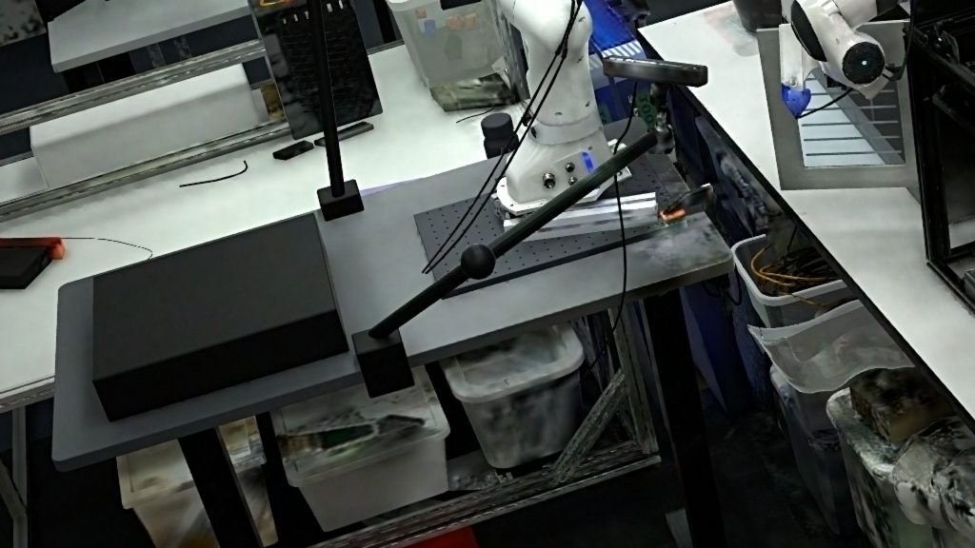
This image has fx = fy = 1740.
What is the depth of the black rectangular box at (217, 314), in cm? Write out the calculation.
Actual size: about 42.4 cm
Edge pixels: (92, 352), (333, 281)
Apparent size = sqrt((333 - 92)^2 + (352 - 281)^2) = 251 px
Depth = focal length * actual size / apparent size = 1740 * 42.4 / 251 = 293.9 cm
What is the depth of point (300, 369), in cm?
292.8
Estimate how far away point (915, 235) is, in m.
3.23
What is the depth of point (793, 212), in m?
3.40
